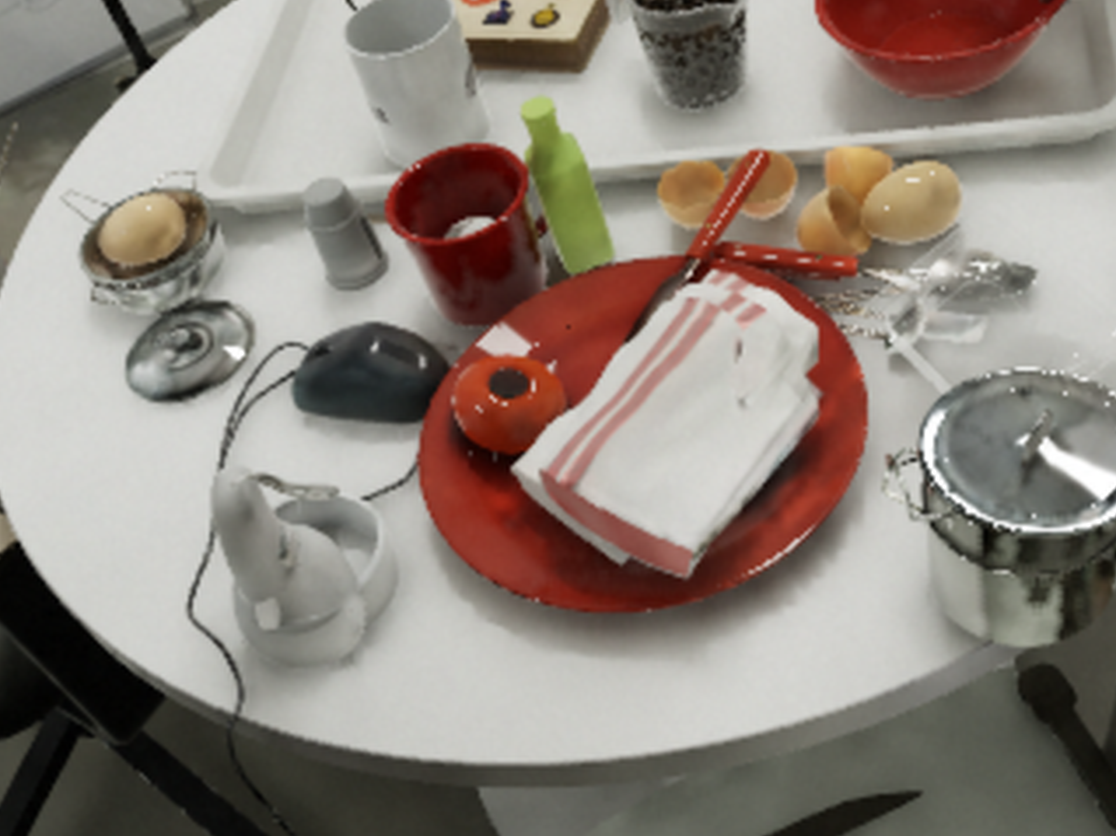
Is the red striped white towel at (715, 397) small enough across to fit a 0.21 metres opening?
yes

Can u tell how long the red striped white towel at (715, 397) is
0.162 metres

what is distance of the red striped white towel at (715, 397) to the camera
0.711 metres

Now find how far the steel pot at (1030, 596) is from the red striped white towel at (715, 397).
0.185 metres

